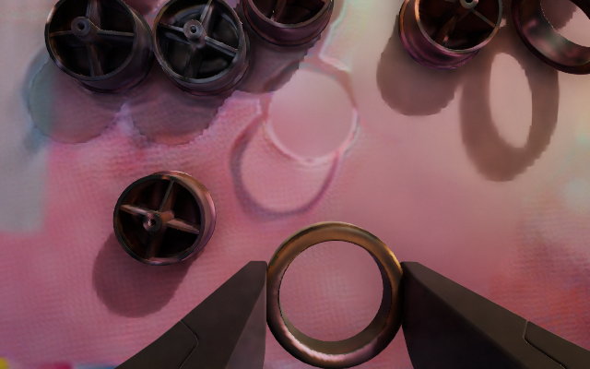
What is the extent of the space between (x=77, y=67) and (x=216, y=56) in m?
0.042

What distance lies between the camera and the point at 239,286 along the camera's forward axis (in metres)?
0.088

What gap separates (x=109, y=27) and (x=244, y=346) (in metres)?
0.109

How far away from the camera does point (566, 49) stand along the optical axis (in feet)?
0.457

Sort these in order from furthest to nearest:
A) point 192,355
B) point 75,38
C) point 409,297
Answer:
point 75,38 > point 409,297 > point 192,355

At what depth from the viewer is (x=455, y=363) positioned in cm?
7.8

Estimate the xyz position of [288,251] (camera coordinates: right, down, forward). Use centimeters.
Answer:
(-0.2, 1.5, 10.1)

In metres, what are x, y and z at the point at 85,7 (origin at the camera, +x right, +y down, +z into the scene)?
(-0.062, -0.052, 0.134)

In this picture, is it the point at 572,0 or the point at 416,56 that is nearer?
the point at 572,0

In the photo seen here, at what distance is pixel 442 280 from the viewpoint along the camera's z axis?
0.093 meters

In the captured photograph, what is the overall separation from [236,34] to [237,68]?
0.013m

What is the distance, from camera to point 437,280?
0.093 m

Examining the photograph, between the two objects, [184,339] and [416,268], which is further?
[416,268]

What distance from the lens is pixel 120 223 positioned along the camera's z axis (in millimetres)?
130

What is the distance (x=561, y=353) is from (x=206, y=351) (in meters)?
0.050

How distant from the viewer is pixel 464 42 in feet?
0.468

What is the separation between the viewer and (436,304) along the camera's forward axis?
0.085 metres
